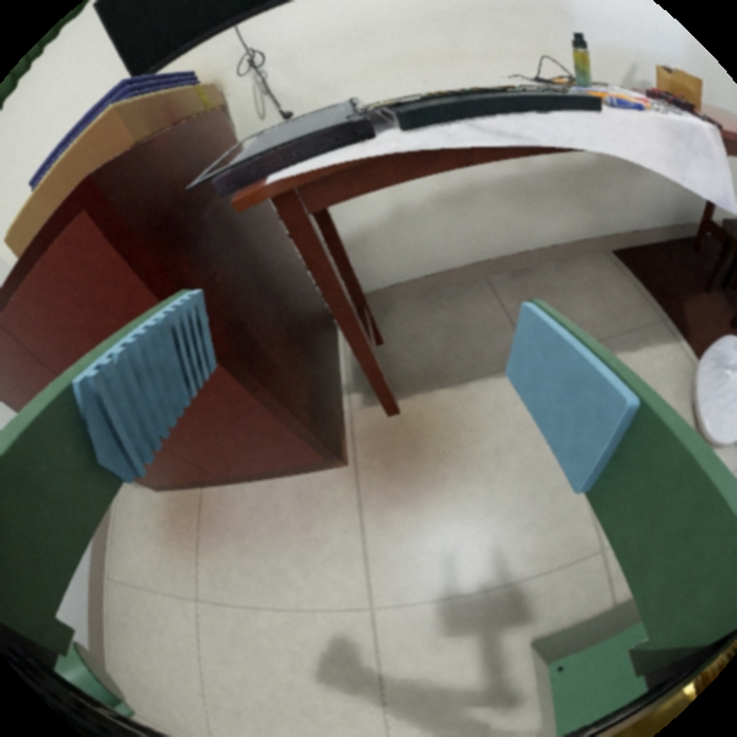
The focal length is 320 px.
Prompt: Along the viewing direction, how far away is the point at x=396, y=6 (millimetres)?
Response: 426 millimetres

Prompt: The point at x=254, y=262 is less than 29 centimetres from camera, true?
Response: no

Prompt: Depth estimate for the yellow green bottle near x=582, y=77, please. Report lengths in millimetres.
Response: 373 millimetres

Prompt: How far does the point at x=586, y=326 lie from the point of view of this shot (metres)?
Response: 0.920 metres

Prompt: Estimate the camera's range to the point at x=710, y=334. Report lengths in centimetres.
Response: 70.2 centimetres

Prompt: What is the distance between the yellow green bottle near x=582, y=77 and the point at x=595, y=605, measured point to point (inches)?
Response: 47.5 inches

